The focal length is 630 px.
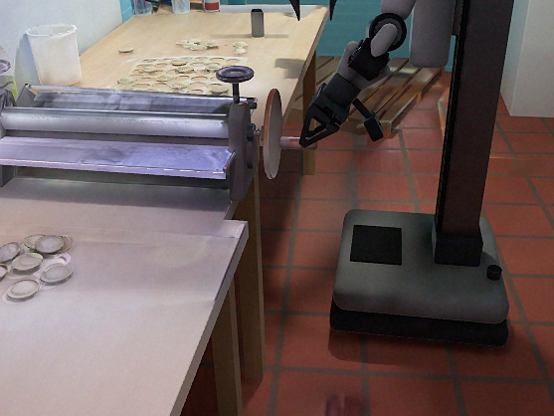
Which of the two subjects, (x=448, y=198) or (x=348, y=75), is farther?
(x=448, y=198)

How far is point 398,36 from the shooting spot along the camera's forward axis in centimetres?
106.2

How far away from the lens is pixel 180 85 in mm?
1656

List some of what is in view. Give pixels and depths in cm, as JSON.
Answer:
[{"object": "white plastic container", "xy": [44, 45], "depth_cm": 162.1}, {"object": "steel dough sheeter machine", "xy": [138, 144], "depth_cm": 116.4}, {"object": "pale dough sheet", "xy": [189, 63], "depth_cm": 185.2}]

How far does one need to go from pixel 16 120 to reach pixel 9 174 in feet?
0.372

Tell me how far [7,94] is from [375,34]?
0.705 metres

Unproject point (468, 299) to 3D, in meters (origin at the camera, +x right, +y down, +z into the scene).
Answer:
(0.514, 0.244, 1.708)

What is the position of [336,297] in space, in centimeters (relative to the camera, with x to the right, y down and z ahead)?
(16.6, 24.8, 177.2)

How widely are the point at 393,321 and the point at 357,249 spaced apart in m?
0.248

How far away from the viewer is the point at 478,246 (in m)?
1.783

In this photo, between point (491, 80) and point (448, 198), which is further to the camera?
point (448, 198)

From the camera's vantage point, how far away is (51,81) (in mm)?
1668

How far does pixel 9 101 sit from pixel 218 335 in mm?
672

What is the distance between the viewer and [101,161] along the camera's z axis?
43.13 inches

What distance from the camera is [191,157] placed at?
3.632ft

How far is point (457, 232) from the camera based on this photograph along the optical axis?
180.6cm

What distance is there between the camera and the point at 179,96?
1.275 metres

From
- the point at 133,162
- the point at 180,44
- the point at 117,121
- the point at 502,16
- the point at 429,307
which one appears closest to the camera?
the point at 133,162
